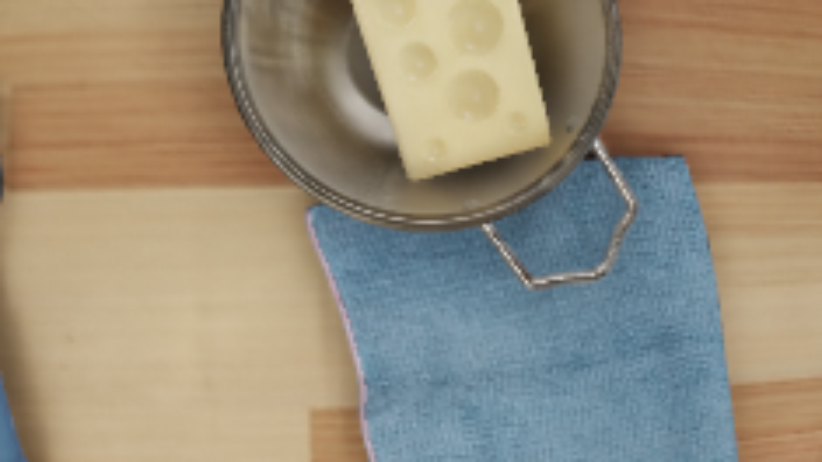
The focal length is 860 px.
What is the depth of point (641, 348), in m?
0.22
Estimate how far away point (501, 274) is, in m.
0.22
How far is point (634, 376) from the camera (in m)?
0.22
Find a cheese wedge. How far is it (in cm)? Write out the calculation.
Pixel: (449, 5)
Opposite edges: (374, 74), (524, 31)
Size in the image = √((524 - 374)² + (74 - 31)²) = 156 px
Physical size ≈ 3.7 cm
Depth = focal length × physical size / size in the image = 860 × 3.7 / 156 = 20.4 cm
